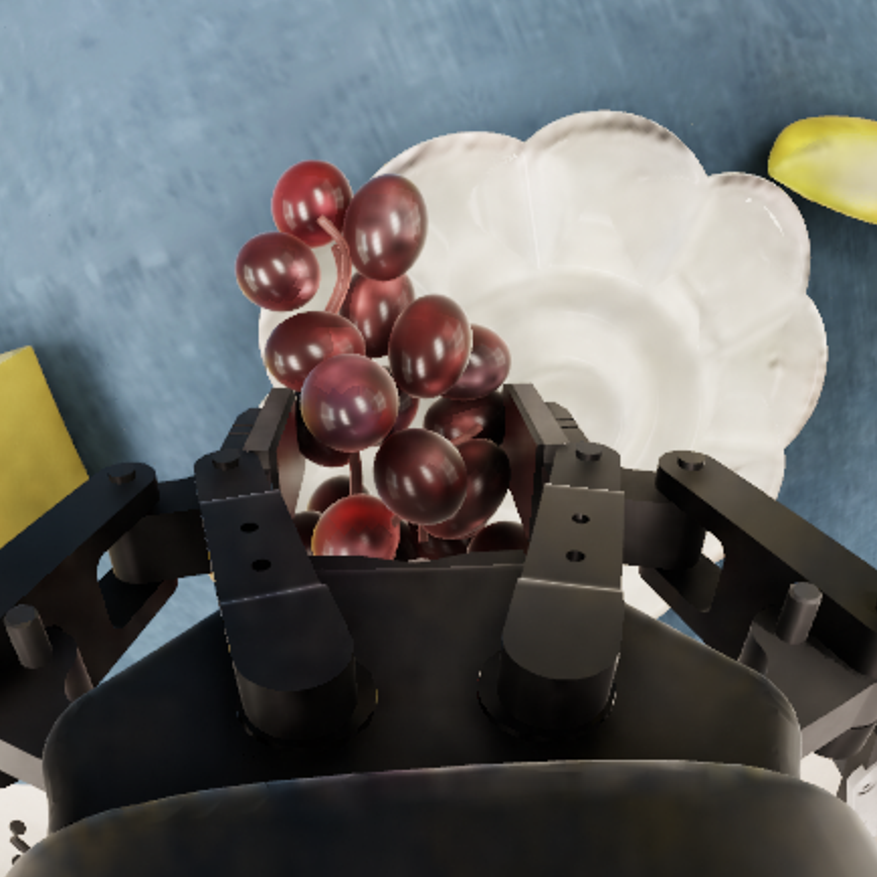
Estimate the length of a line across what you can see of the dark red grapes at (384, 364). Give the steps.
Real size ≈ 4.9 cm
Endpoints: (286, 387), (501, 337)
Size in the image = sqrt((501 - 286)^2 + (387 - 337)^2) = 221 px
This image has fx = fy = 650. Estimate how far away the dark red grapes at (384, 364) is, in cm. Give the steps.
Depth = focal length * real size / size in the image = 650 * 4.9 / 221 = 14.4 cm
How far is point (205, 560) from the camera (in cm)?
10.8
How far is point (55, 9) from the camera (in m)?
0.167
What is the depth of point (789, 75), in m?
0.177
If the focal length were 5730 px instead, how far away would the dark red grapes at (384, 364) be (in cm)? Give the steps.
Depth = focal length * real size / size in the image = 5730 * 4.9 / 221 = 127.0 cm
